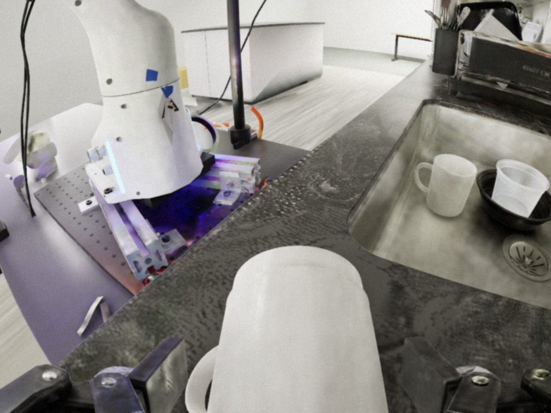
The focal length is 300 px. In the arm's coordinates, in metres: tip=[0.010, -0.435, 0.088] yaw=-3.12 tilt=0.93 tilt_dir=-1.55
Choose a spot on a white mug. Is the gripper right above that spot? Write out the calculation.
White mug: pixel (455, 182)
Spot straight below the gripper: (294, 380)
Gap right in the picture ≈ 0.259 m
Gap up in the picture ≈ 0.314 m
Picture right, in the arm's axes = (cos(yaw), sin(yaw)) = (cos(-3.12), sin(-3.12)) = (-1.000, -0.022)
Picture up, in the arm's axes = (-sin(yaw), cos(yaw)) = (0.022, -1.000)
Move = gap right × picture right + gap up × picture up = 0.259 × (-1.000, -0.022) + 0.314 × (0.022, -1.000) = (-0.252, -0.320) m
New position = tip + move = (0.010, -0.435) + (-0.252, -0.320) = (-0.242, -0.755) m
Distance to move = √((-0.252)² + (-0.320)²) = 0.407 m
Lined up (within 0.02 m)? 0.407 ≥ 0.02, so no
